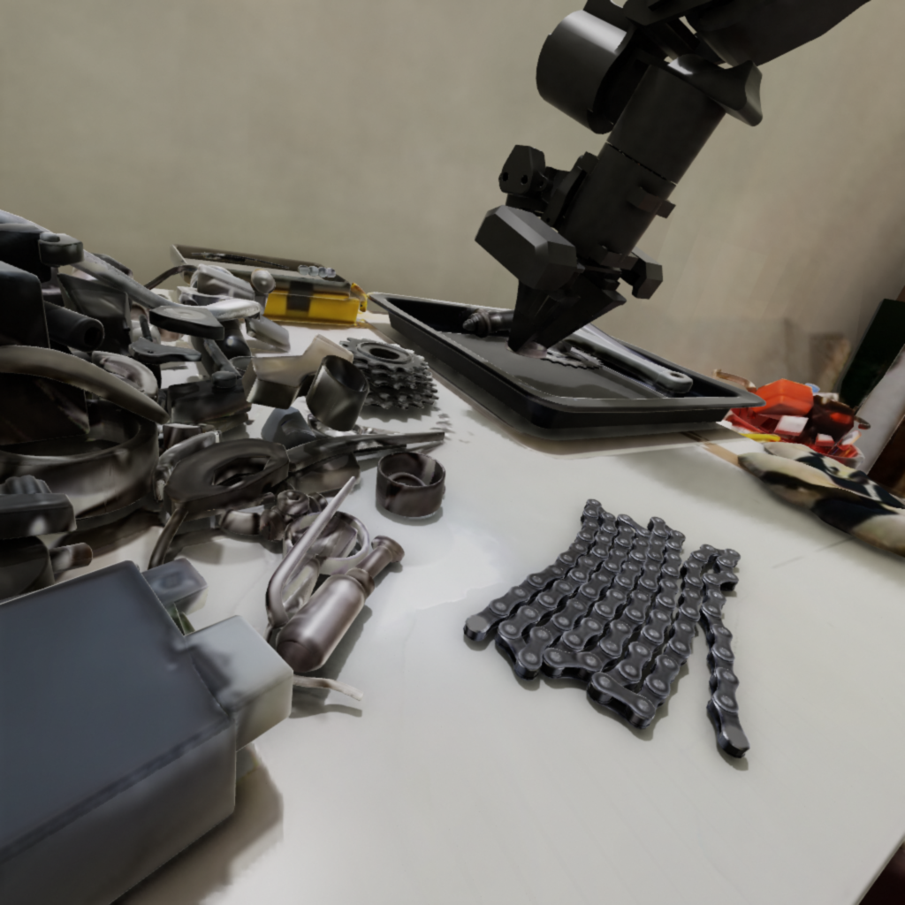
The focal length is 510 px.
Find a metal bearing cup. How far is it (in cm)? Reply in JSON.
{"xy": [410, 467], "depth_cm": 25.8}
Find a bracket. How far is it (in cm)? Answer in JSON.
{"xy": [345, 395], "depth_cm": 23.1}
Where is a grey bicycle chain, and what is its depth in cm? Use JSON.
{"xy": [642, 564], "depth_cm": 23.2}
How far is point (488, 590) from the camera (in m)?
0.202
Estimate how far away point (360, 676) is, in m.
0.154
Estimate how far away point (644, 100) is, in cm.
31.3
